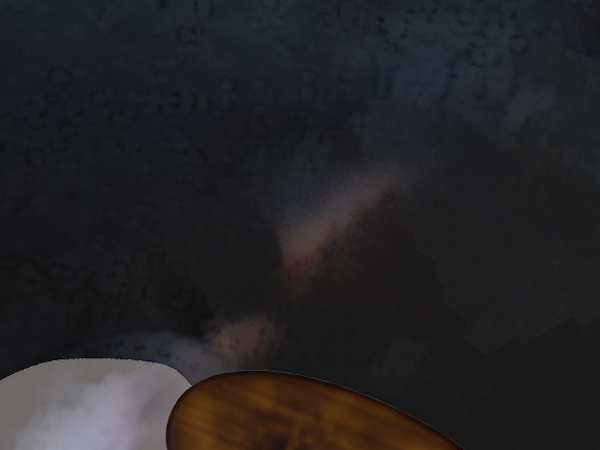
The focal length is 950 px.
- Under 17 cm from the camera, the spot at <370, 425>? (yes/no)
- No
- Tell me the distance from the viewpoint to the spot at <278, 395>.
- ~33.9 cm
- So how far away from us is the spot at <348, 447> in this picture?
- ~33.6 cm
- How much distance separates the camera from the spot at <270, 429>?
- ~33.5 cm
